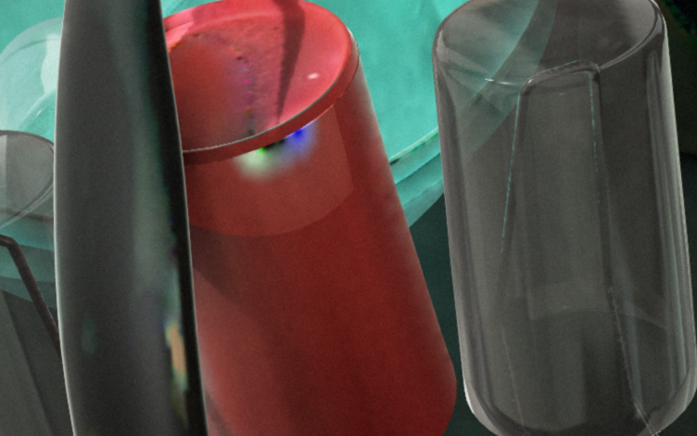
Judging from the image, how far is the glass near [542, 250] from the spot at pixel [80, 257]? In meters, please.
Answer:
0.109 m
Say the depth of the glass near [542, 250]. In meters, please.
Answer:
0.357 m
What's the z-distance of the spot at pixel [84, 352] from the camera? In meters, please.
Answer:
0.285 m
Distance, the spot at pixel [125, 82] to the spot at pixel [120, 428]? In meters, please.
Answer:
0.067 m
How far from the camera would you say the spot at pixel [80, 257] is? In meters, please.
Answer:
0.294 m
How far would I have to move to get from the spot at pixel [73, 284] to the spot at pixel [84, 352] in a straight line? In meters, please.
Answer:
0.014 m
Is the spot at pixel [73, 284] further back in the scene than the spot at pixel [198, 35]? Answer yes or no.
Answer:
No
